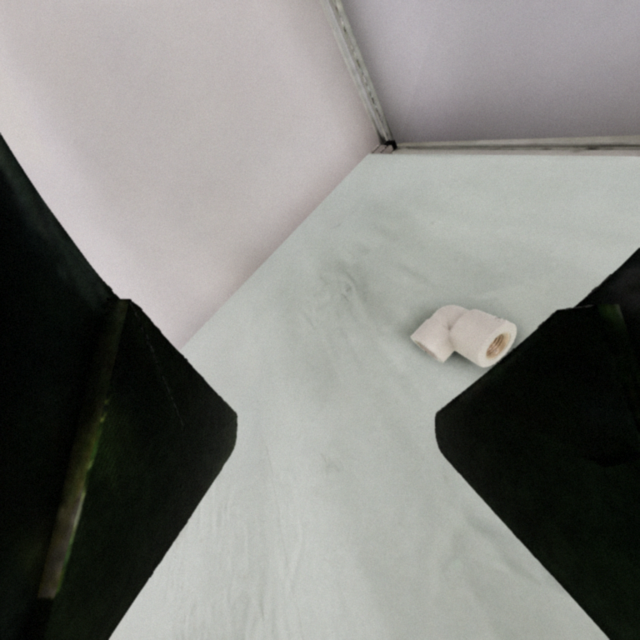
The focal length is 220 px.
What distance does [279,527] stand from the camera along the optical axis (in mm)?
207

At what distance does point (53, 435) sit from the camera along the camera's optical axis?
2.9 cm

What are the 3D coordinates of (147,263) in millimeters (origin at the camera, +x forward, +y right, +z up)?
(501, -390, 128)

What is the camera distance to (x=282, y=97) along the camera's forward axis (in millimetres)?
422

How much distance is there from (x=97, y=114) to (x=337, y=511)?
0.642m

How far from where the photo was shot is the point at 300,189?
523 mm

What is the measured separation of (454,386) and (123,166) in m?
0.613

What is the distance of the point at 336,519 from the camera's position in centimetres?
18.2

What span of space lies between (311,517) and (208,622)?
142 mm

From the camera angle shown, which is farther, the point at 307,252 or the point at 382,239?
the point at 307,252

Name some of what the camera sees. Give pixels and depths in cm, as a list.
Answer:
- white pipe fitting [457, 327]: 16.4 cm

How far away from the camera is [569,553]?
0.040 m

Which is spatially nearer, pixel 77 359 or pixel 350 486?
pixel 77 359

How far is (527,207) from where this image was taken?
0.213 metres

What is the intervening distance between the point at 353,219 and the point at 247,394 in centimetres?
34.5

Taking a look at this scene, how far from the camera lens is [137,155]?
15.73 inches

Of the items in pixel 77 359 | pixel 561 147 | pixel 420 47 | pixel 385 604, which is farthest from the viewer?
pixel 420 47

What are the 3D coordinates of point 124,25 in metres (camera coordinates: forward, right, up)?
(0.321, -0.284, 0.428)
